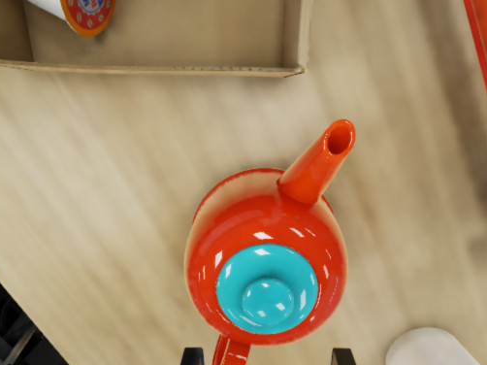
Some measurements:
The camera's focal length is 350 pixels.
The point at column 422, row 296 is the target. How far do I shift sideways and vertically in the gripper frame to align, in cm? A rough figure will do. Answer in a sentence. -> To line the gripper up with the point at column 422, row 296 in its own frame, it should move 14 cm to the right and 5 cm down.
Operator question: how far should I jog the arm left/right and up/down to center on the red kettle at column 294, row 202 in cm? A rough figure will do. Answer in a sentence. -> Depth aside, aligning with the red kettle at column 294, row 202 needs a move of 2 cm to the right and 5 cm up.
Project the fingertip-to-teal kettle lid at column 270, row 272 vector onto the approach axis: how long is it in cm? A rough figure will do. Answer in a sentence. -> The along-axis distance from the fingertips to the teal kettle lid at column 270, row 272 works out to 5 cm.
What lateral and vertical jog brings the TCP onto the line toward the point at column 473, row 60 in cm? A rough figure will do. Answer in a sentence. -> To line the gripper up with the point at column 473, row 60, it should move 14 cm to the right and 13 cm up.
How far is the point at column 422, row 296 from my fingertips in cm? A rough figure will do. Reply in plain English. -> Straight-line range from the fingertips to the point at column 422, row 296: 20 cm.
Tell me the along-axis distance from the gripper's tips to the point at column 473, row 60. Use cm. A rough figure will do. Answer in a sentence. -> Counting only the direction the gripper points, the point at column 473, row 60 is ahead of the jaw tips by 14 cm.
